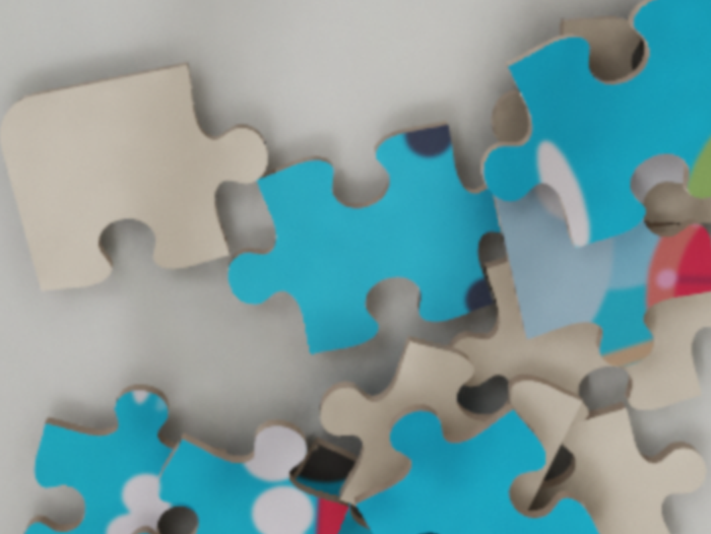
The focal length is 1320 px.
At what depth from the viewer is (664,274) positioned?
188 mm

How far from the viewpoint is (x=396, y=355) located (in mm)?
195

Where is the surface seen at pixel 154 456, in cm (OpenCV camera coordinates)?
(-3.0, 2.8, 19.5)

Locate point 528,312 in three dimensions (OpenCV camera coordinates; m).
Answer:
(0.024, 0.006, 0.189)

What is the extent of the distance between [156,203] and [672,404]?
0.272 ft

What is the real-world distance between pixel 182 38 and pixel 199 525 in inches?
2.82

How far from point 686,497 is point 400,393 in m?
0.050

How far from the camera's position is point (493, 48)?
182 mm

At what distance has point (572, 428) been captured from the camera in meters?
0.198

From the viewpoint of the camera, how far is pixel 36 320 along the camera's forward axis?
190 mm

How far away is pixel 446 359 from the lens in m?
0.190

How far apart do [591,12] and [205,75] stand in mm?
53

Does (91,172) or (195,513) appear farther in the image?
(195,513)

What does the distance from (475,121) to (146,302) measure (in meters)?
0.053

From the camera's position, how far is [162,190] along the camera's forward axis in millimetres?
182

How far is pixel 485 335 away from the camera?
0.635 ft

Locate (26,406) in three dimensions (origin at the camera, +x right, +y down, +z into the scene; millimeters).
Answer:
(-49, 21, 194)

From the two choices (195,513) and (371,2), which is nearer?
(371,2)

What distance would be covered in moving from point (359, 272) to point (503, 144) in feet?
0.089

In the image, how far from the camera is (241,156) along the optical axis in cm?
18.1
